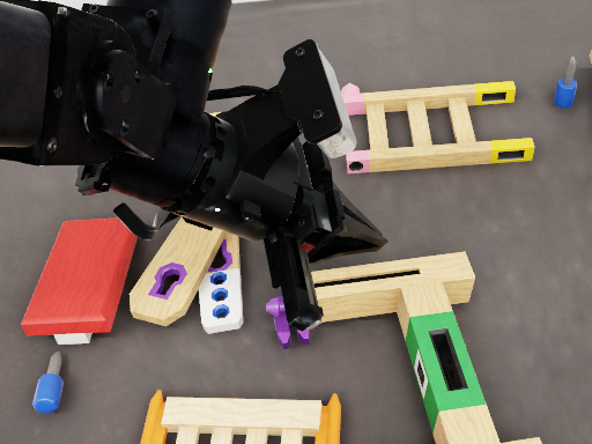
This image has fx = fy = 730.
At what distance from the camera does the long flat wooden plank @ <209, 310> appear? Tell me briefly. About 21.4 inches.
For the surface at <209, 177> and the red rectangular block @ <95, 258>, which is farther from the camera? Tell me briefly. The red rectangular block @ <95, 258>, by depth.
Where along the depth axis is the surface at <140, 44>, counting from the camera? Tell me briefly. 13.4 inches, roughly.
distance from camera to the surface at <523, 213>? Tell me briefly. Looks like 23.3 inches.
